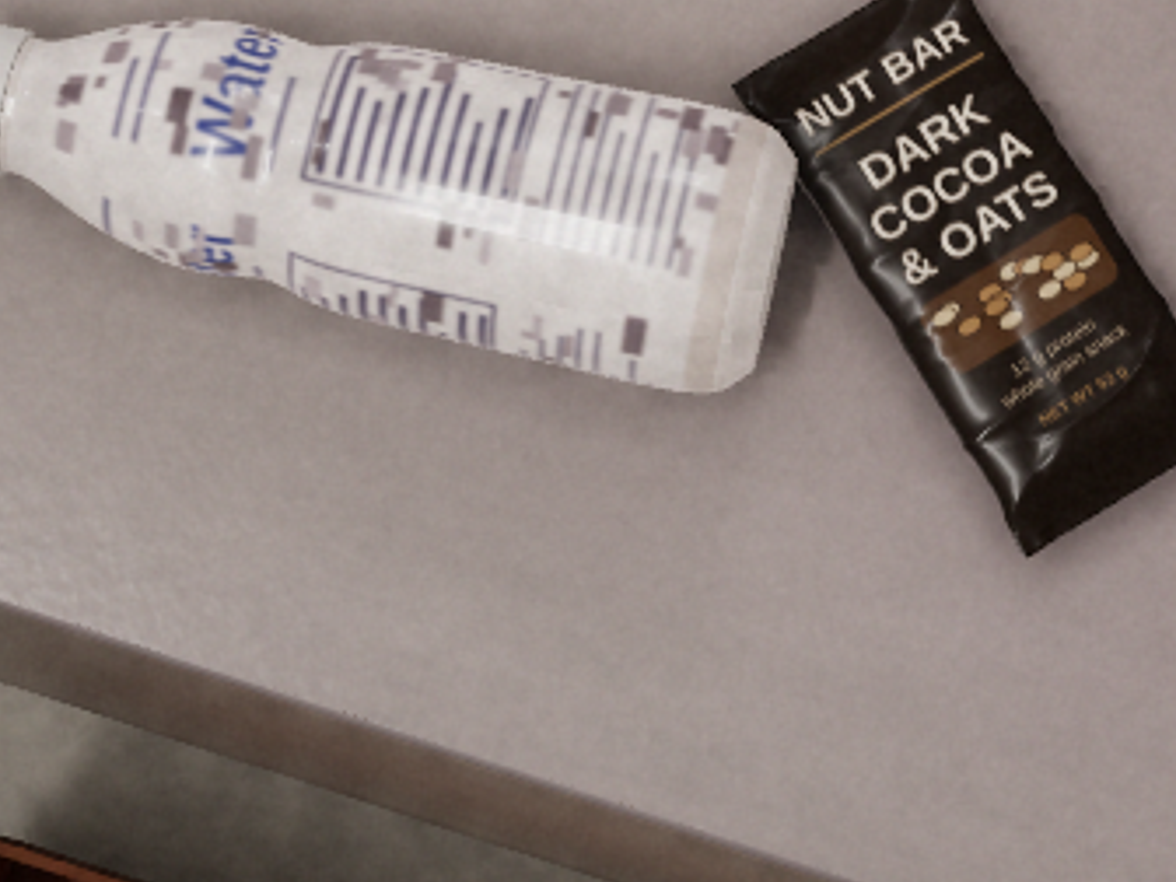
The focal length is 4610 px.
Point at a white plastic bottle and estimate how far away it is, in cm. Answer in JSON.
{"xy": [659, 190], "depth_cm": 103.7}
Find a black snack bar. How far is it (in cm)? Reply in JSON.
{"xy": [971, 313], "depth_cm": 109.3}
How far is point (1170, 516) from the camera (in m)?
1.104
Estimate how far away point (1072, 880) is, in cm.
108.9
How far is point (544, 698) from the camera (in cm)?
108.6
